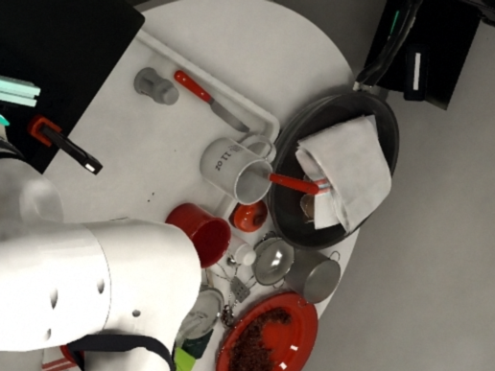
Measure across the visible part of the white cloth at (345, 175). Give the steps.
Real size ≈ 18.2 cm
Endpoints: (332, 125), (358, 223)
Size in pixels = √((358 − 332)² + (223 − 125)²) = 101 px
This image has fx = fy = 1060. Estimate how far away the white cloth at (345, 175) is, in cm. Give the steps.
Depth = focal length × real size / size in pixels = 1060 × 18.2 / 101 = 191.0 cm
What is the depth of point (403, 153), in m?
2.21
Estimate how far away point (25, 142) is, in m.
1.31
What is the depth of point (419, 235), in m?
2.18
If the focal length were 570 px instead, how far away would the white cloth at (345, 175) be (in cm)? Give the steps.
Depth = focal length × real size / size in pixels = 570 × 18.2 / 101 = 102.7 cm
